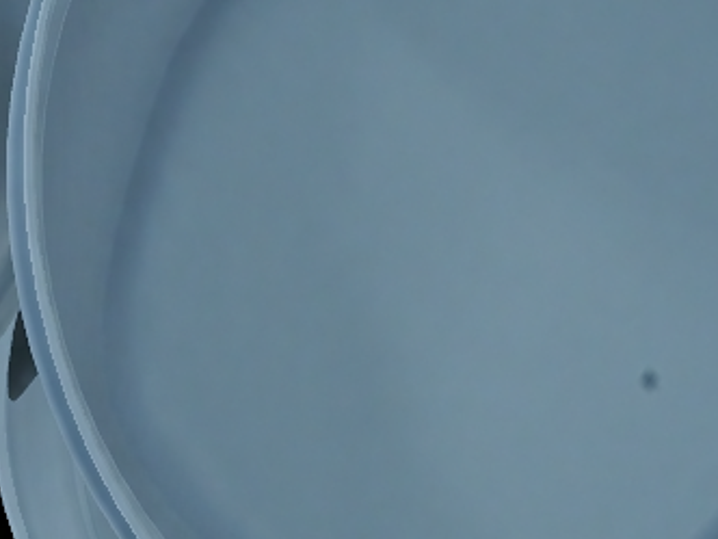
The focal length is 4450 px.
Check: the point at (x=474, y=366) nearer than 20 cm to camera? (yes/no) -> No
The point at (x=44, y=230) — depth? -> 33.4 cm
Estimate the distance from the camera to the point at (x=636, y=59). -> 35.7 cm
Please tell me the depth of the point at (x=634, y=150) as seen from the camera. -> 35.6 cm
